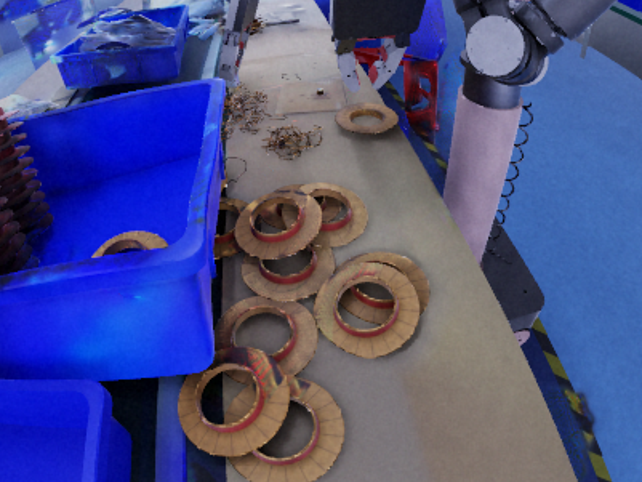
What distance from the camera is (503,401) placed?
41.4 centimetres

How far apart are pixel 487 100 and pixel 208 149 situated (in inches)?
24.33

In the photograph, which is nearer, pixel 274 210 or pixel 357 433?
pixel 357 433

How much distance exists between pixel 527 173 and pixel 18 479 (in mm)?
2295

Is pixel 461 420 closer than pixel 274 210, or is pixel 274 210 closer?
pixel 461 420

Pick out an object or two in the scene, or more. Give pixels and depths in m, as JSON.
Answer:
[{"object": "blue crate", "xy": [98, 63], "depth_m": 1.068}, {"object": "ribbed brown ring", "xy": [386, 114], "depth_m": 0.838}]

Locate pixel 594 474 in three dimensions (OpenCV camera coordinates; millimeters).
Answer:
(857, 746, 936)

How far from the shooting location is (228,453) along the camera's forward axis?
379 millimetres

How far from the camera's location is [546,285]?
4.822 ft

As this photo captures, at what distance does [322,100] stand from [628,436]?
1.439 m

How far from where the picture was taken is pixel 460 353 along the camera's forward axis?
465 mm

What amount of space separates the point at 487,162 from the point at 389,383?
2.104 ft

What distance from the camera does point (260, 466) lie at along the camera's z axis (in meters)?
0.380

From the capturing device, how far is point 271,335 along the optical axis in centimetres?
50.1

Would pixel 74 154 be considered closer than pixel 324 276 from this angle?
No

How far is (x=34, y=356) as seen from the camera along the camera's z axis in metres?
0.388

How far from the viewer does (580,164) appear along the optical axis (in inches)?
79.43

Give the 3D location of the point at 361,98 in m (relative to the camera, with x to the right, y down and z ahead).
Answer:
(0.097, -0.339, 0.931)
